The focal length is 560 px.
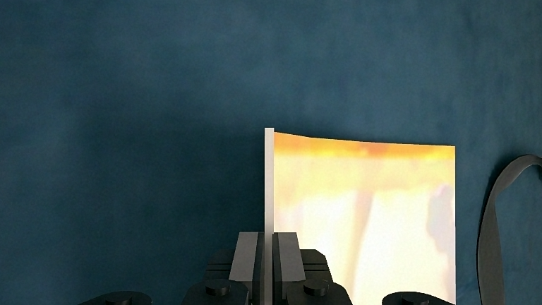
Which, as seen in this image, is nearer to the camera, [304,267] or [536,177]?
[304,267]

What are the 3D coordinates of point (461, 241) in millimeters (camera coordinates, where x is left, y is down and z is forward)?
(-114, 53, 337)

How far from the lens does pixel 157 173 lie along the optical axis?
0.664ft

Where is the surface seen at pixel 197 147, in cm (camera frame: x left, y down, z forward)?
(2.8, -0.2, 21.3)

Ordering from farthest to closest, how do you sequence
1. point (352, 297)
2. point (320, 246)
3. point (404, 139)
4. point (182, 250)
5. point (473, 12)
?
point (473, 12) → point (404, 139) → point (352, 297) → point (320, 246) → point (182, 250)

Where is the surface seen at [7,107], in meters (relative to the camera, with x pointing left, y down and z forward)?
(0.079, -0.013, 0.169)

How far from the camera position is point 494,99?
1.160 ft

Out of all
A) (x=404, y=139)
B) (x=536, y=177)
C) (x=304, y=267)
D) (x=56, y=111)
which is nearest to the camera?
(x=304, y=267)

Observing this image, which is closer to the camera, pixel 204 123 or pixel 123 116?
pixel 123 116

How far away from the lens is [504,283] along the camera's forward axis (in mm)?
374

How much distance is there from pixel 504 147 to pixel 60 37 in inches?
11.39

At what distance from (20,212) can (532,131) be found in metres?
0.337

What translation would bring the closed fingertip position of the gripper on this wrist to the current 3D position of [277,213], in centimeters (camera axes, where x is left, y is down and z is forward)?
(-0.3, -1.2, 4.2)

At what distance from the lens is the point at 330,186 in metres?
0.243

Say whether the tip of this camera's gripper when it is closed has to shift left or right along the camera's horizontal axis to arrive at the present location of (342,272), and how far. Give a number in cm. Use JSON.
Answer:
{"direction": "right", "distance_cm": 3.3}

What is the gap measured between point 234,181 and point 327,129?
0.186 ft

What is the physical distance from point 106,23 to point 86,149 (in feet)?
0.138

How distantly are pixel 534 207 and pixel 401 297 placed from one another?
1.094 feet

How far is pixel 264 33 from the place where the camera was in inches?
9.10

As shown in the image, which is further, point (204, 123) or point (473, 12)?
point (473, 12)

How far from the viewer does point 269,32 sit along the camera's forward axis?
233mm

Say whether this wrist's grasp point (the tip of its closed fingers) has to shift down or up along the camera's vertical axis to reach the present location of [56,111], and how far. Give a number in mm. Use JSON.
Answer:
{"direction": "up", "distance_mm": 46}

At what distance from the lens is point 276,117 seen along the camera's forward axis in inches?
9.35

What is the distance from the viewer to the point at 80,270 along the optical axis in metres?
0.186

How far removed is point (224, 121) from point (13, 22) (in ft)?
0.270

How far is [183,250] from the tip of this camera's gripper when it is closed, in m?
0.069

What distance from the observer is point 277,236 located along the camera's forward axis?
14.8 centimetres
